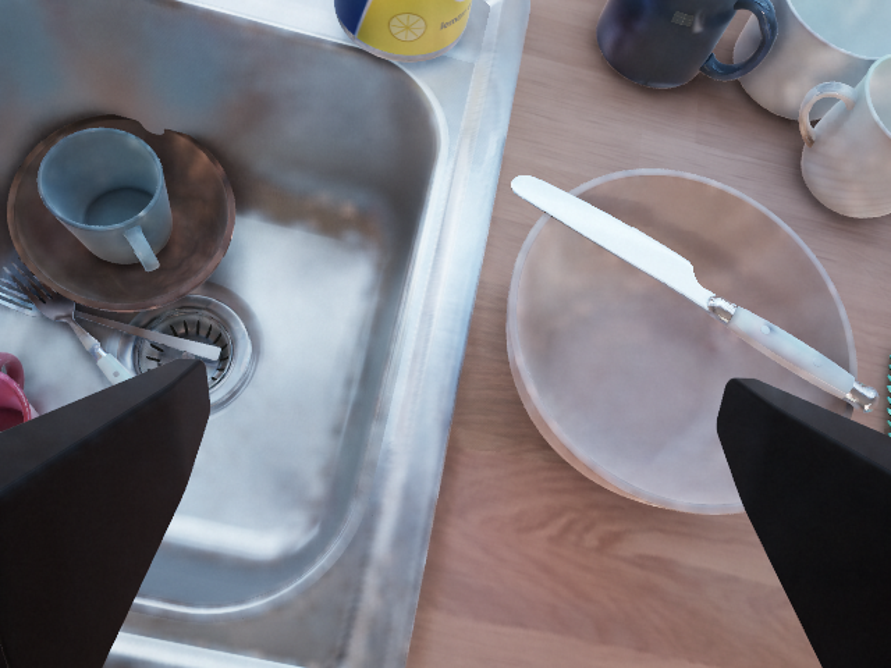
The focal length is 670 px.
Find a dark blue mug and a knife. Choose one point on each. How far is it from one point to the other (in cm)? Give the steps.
Dark blue mug: at (682, 28), depth ≈ 46.6 cm
Knife: at (558, 202), depth ≈ 36.7 cm
Gap across the image ≈ 17.5 cm
Depth gap = 46.6 − 36.7 = 9.9 cm
Distance = √(gap across the image² + depth gap²) = √(17.5² + 9.9²) = 20.1 cm
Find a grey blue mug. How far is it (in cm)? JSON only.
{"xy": [96, 192], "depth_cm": 60.0}
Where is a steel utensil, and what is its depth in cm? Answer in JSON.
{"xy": [202, 348], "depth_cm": 60.6}
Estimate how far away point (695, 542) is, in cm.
40.1
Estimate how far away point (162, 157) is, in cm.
62.7
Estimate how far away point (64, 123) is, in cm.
59.5
